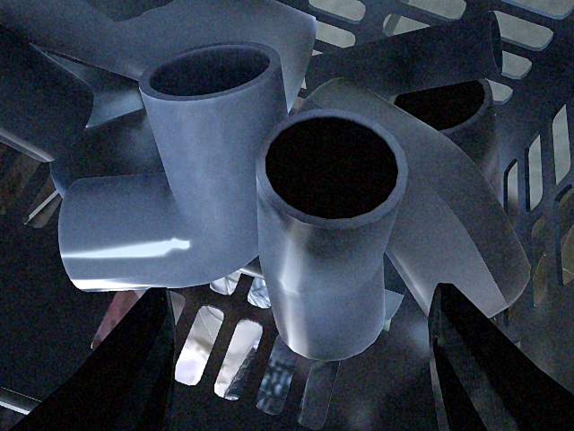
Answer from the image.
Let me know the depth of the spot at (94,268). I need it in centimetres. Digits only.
21.0

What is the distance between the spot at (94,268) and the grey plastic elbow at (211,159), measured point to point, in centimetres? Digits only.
7.0

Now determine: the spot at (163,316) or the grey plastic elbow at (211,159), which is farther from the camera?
grey plastic elbow at (211,159)

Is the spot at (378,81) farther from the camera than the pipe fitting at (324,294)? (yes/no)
yes

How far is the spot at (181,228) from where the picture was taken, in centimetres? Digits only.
20.1

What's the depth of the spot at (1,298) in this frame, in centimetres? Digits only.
24.7

